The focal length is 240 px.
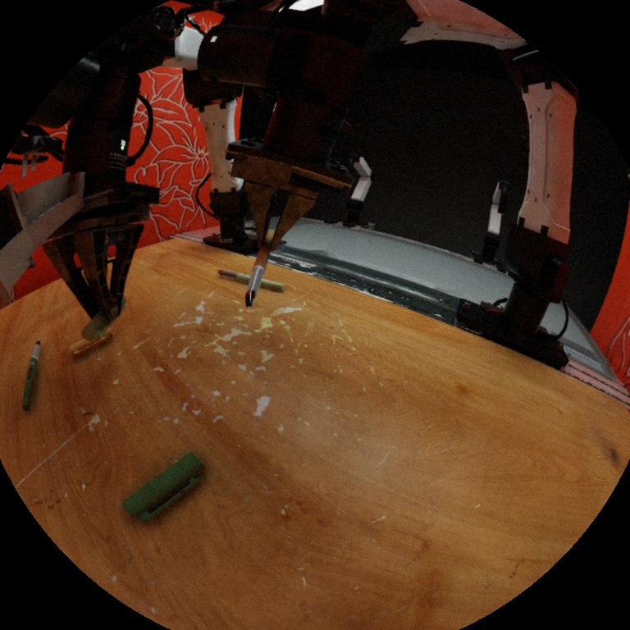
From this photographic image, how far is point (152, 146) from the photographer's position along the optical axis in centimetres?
48.0

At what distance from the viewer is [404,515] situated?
9.3 cm

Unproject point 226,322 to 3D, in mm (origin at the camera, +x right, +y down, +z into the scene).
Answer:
(-97, 9, 249)

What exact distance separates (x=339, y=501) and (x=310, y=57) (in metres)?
0.282

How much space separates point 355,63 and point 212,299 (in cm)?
29.9

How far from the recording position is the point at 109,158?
94mm

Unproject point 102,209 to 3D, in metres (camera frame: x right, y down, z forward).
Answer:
(-0.161, -0.080, 0.117)

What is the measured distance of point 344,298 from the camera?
12.67 inches

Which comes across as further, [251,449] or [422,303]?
[422,303]

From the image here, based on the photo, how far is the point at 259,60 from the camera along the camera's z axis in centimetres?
9.5

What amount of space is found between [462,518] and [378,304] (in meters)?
0.264

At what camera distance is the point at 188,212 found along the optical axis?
694mm

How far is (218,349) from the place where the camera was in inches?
8.27

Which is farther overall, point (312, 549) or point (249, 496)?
point (249, 496)

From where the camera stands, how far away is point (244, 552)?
72 mm

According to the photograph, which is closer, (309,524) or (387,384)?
(309,524)

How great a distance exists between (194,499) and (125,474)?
51 millimetres
